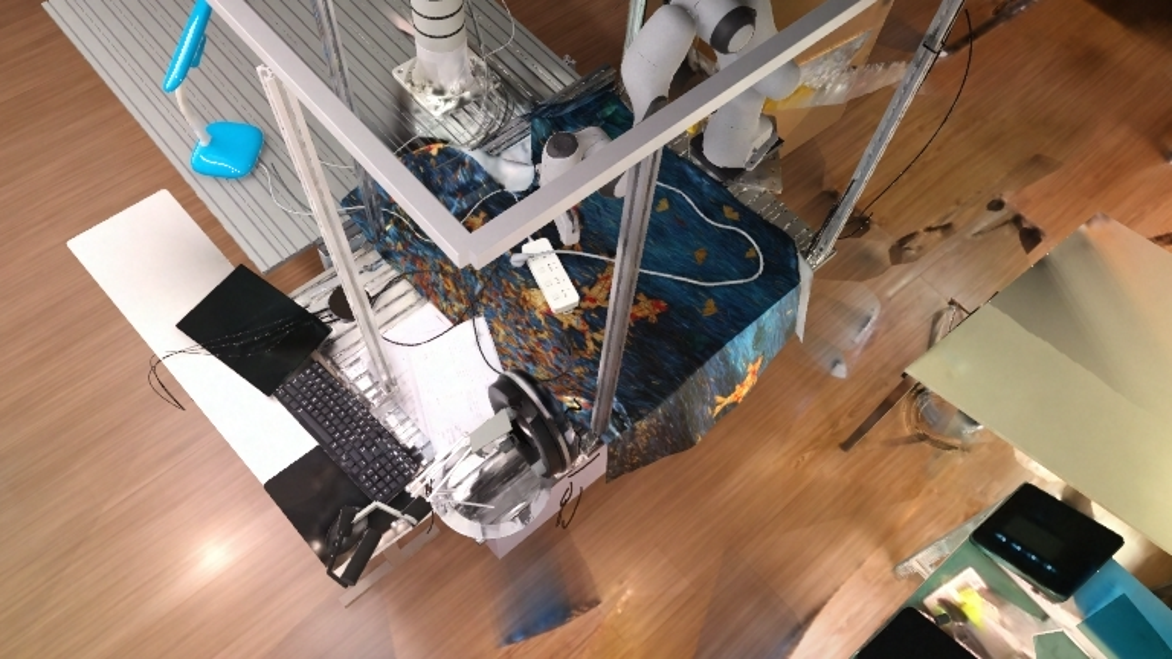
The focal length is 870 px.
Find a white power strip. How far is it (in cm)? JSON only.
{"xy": [550, 275], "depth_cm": 218.8}
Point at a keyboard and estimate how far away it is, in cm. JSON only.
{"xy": [333, 403], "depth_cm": 200.6}
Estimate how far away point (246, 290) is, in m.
2.132
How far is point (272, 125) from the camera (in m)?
2.310
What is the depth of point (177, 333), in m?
2.092
